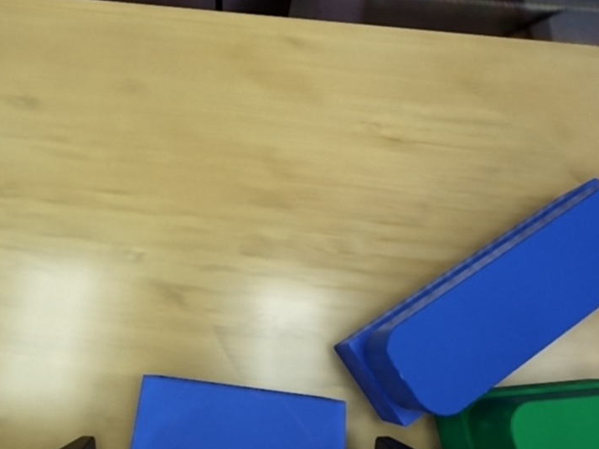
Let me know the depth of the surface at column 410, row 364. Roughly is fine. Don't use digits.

Thirteen centimetres.

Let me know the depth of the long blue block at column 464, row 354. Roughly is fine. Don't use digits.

Thirteen centimetres.

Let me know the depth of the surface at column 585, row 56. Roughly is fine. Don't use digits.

Twenty-five centimetres.

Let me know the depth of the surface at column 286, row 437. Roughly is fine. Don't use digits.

Twelve centimetres.

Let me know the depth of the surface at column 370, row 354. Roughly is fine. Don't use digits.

Fourteen centimetres.

